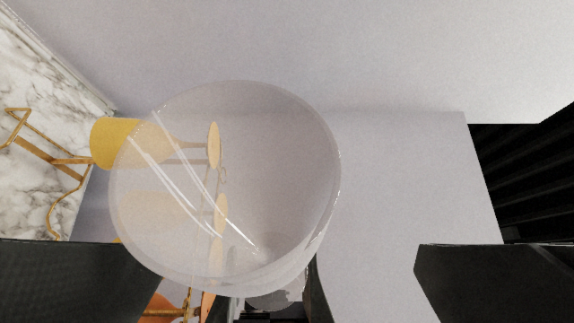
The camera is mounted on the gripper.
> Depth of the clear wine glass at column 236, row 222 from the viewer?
Measured from the camera, the clear wine glass at column 236, row 222 is 143 millimetres away.
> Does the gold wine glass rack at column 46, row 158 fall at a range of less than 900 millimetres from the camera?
yes
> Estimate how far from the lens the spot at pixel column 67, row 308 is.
The image puts the spot at pixel column 67, row 308 at a depth of 47 millimetres.
